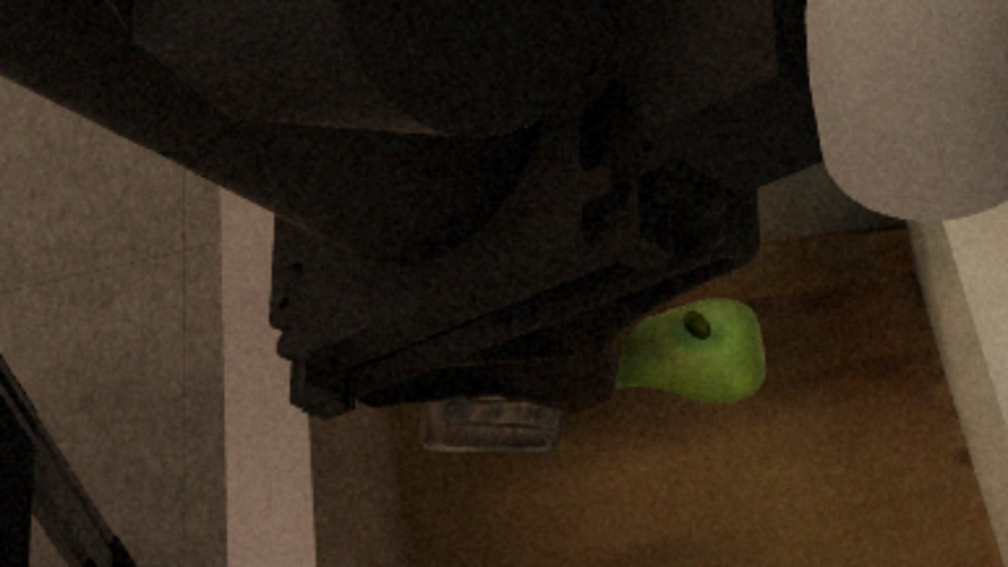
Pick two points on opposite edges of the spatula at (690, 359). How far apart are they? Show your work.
True span ≈ 2.1 cm
Opposite edges: (690, 303), (690, 399)
Span in the image = 399 − 303 = 96 px
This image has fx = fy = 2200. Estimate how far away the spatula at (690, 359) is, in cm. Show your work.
Depth = focal length × true span / span in the image = 2200 × 2.1 / 96 = 48.1 cm
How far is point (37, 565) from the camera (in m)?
1.133
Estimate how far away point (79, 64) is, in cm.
35.2
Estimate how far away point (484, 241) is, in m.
0.399
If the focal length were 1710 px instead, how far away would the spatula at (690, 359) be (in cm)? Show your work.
Depth = focal length × true span / span in the image = 1710 × 2.1 / 96 = 37.4 cm
